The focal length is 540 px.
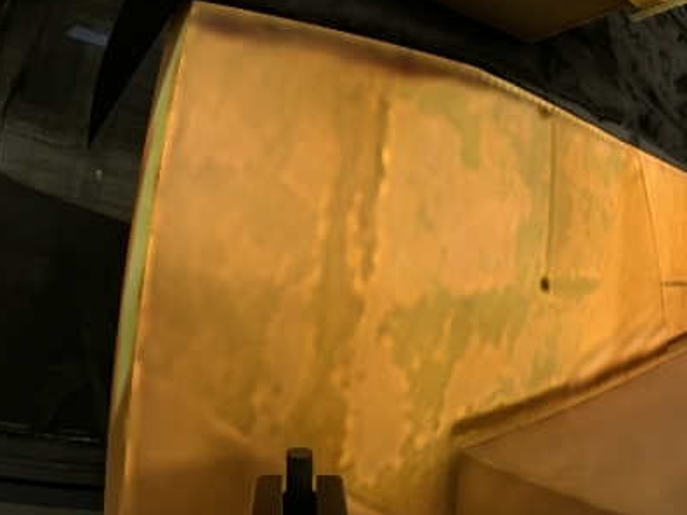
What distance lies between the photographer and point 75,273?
87.2 cm

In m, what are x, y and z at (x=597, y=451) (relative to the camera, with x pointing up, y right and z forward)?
(-0.065, 0.082, 0.154)

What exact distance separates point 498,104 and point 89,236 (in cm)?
86.9

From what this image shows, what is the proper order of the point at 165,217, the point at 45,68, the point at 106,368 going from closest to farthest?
the point at 165,217 < the point at 106,368 < the point at 45,68

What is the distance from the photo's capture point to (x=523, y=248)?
0.183 meters

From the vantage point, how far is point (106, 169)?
2.940 ft

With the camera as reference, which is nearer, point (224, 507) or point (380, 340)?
point (224, 507)

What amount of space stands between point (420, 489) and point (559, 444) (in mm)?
48

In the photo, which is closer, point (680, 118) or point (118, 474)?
point (118, 474)

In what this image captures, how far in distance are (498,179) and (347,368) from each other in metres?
0.081

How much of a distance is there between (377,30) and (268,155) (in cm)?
5.2

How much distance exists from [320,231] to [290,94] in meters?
0.037

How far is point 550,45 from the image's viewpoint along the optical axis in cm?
18.5

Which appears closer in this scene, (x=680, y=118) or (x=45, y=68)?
(x=680, y=118)

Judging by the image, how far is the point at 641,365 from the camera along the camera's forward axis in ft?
0.759

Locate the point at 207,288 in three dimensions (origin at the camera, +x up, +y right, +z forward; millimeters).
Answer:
(-8, -33, 128)

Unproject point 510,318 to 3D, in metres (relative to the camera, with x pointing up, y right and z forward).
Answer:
(-0.022, 0.058, 0.181)

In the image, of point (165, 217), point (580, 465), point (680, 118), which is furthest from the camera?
point (680, 118)

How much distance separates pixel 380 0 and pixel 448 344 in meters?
0.109

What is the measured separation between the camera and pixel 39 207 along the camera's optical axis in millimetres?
829

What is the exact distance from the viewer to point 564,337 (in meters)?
0.197

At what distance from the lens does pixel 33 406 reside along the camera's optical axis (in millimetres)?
841

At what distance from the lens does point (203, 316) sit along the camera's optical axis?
128mm
